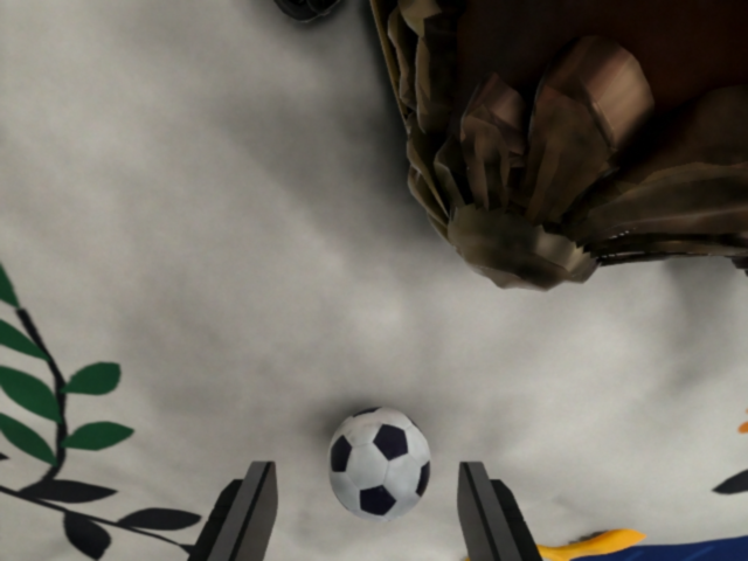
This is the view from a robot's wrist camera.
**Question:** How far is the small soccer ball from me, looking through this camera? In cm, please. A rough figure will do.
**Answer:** 12 cm

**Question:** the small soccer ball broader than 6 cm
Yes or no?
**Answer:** no

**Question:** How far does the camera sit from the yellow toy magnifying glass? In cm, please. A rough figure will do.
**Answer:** 19 cm

